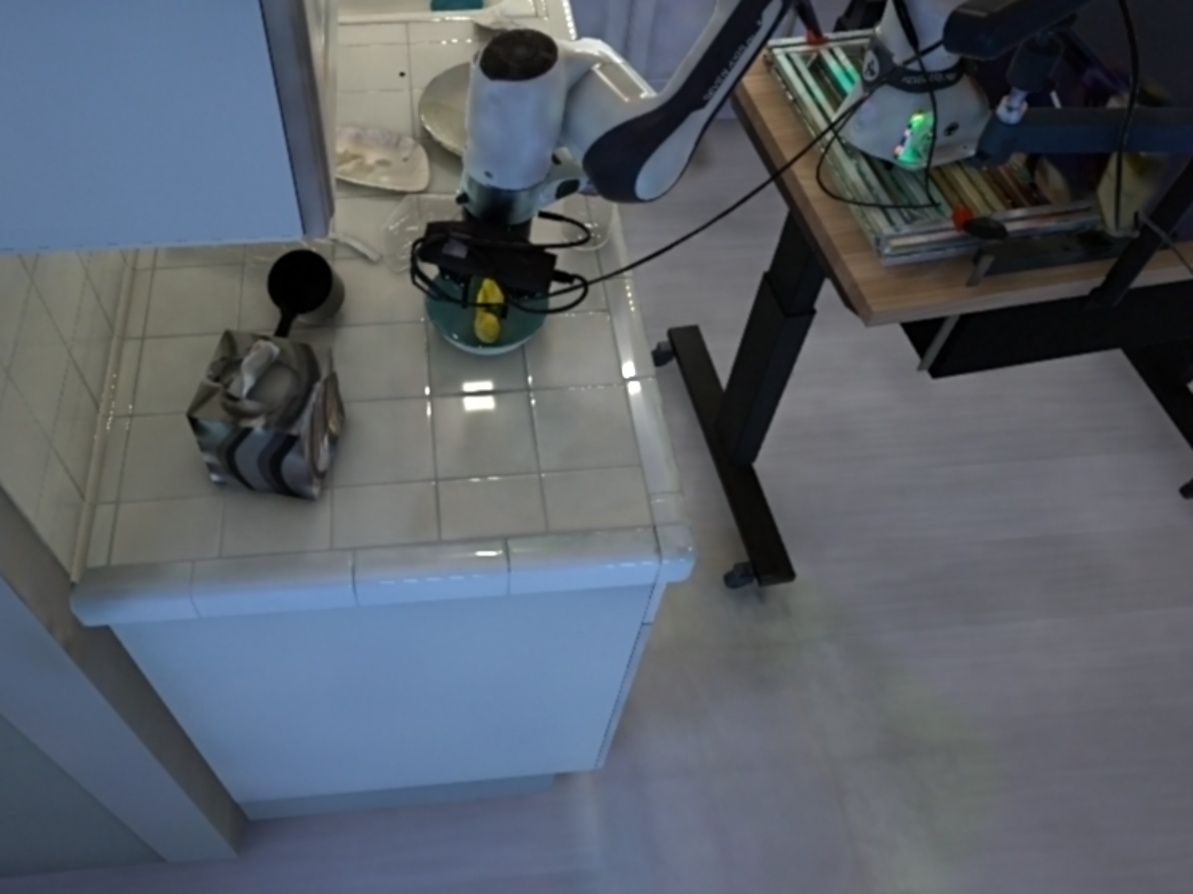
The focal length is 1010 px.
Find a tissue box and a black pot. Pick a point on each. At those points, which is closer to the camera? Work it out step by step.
Tissue box: at (234, 439), depth ≈ 99.1 cm
Black pot: at (302, 276), depth ≈ 121.9 cm
Depths: 99.1 < 121.9
Answer: tissue box
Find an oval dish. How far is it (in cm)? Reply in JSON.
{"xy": [379, 169], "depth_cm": 137.5}
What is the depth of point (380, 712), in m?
1.358
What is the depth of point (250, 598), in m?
1.008
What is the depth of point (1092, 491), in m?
2.161
